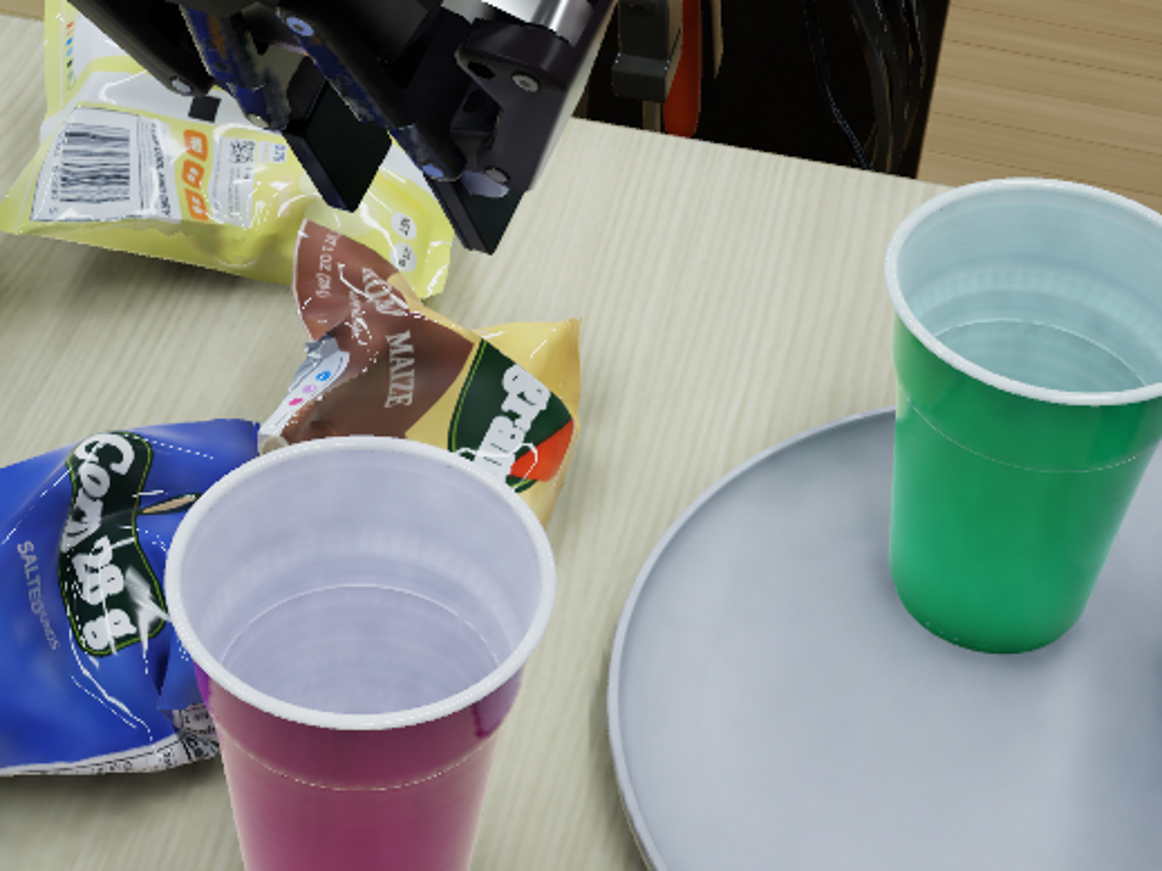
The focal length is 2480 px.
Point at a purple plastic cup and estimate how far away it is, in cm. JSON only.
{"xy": [375, 607], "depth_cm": 64.5}
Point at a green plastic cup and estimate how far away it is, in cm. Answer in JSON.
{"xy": [992, 469], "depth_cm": 66.2}
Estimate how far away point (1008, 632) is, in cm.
71.1
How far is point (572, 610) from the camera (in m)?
0.736
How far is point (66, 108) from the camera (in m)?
0.842
